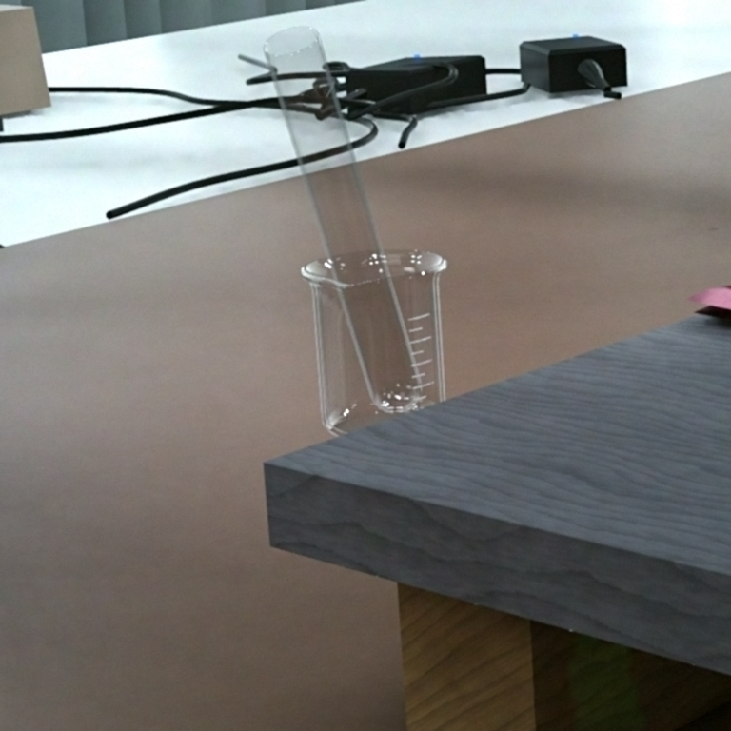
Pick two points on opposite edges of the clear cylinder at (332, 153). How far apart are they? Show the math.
Physical span ~ 1.8 cm
Edge pixels: (299, 164), (352, 148)
Span in pixels = sqrt((352 - 299)**2 + (164 - 148)**2) = 55 px
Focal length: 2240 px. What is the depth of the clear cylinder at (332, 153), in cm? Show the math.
Distance = focal length * physical span / span in pixels = 2240 * 1.8 / 55 = 73.3 cm
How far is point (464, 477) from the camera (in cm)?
47.6
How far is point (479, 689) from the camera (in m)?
0.49
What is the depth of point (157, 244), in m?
1.14
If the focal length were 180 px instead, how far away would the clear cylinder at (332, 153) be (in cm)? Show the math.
Distance = focal length * physical span / span in pixels = 180 * 1.8 / 55 = 5.9 cm
